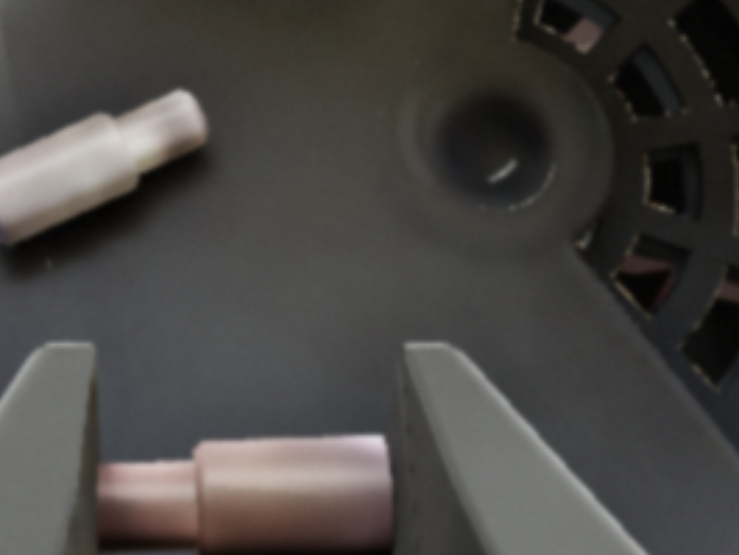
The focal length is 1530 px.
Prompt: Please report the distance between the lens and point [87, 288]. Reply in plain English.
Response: 12.4 centimetres, roughly.

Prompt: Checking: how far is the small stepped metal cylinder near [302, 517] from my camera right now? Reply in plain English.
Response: 8.6 centimetres.

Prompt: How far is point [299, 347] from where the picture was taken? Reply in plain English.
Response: Approximately 12.5 centimetres.

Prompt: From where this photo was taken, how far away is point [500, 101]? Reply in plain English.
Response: Its depth is about 13.2 centimetres.

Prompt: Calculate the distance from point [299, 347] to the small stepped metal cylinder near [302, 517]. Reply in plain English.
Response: Around 4.0 centimetres, point to point.

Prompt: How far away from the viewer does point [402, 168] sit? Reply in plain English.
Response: Maybe 12.9 centimetres.

